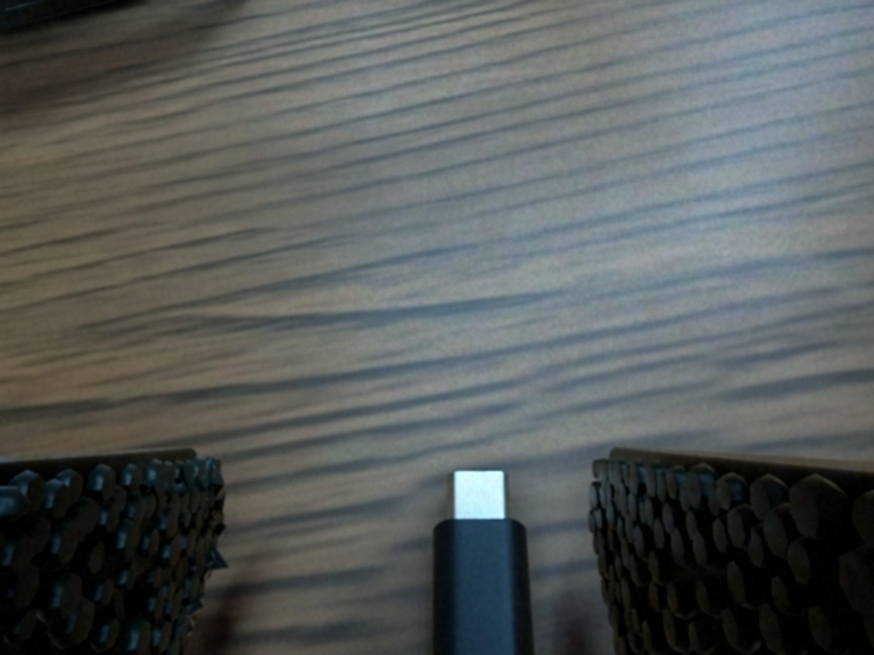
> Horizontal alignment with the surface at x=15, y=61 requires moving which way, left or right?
left
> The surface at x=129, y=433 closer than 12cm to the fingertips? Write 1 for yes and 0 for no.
1
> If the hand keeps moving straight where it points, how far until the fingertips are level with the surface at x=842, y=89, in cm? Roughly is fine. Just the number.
10
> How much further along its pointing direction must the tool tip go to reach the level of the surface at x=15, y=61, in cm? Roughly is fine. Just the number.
11
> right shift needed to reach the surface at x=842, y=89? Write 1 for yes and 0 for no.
1
